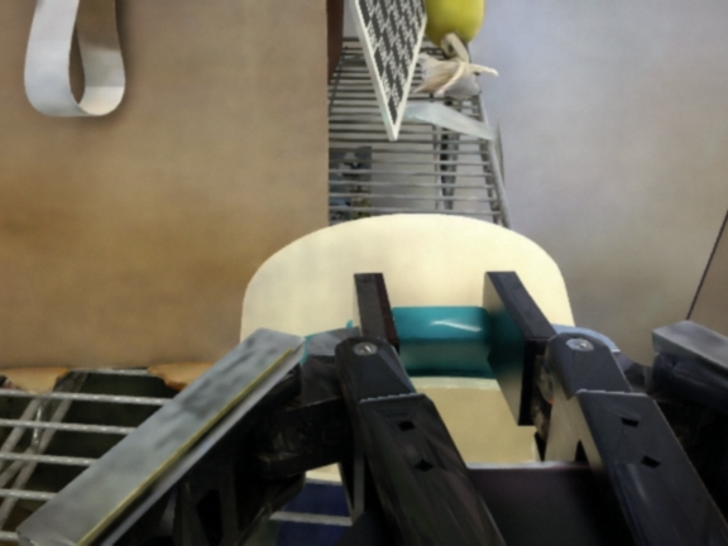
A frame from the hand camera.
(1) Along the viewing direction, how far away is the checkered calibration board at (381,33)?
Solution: 0.516 metres.
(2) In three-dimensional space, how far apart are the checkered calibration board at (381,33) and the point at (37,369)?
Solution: 0.355 metres.
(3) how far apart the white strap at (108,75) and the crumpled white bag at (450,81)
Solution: 0.409 metres.
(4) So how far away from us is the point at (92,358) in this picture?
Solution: 0.341 metres.
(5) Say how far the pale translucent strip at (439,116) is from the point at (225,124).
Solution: 0.329 metres.
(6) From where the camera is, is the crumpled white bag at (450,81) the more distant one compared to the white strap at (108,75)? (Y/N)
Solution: Y.
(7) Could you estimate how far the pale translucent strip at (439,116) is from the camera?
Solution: 0.602 metres.
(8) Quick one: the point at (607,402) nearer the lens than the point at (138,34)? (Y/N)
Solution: Y.
